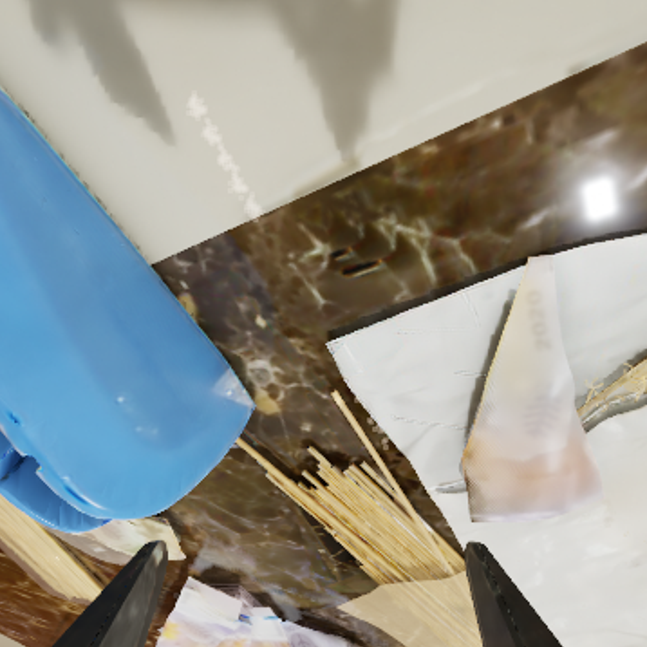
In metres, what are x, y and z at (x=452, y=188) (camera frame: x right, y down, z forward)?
(0.046, -0.045, 0.163)

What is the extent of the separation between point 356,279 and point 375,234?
0.021 meters

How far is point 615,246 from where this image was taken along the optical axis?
0.515ft

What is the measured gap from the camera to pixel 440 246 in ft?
0.574

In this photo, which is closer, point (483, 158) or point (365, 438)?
point (483, 158)

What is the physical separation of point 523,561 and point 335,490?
0.126m

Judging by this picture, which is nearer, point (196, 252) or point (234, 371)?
point (196, 252)

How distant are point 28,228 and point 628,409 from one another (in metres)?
0.253

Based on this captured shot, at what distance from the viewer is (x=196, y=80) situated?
0.163m

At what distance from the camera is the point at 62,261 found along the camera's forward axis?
0.174 meters

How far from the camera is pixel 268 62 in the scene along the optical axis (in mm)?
155

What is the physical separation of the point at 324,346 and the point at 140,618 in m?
0.151

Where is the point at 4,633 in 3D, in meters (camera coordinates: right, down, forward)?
(-0.510, 0.504, 0.676)

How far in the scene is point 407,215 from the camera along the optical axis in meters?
0.171

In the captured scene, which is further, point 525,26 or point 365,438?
point 365,438

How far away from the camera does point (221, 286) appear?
0.682ft

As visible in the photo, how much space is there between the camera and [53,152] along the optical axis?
185mm
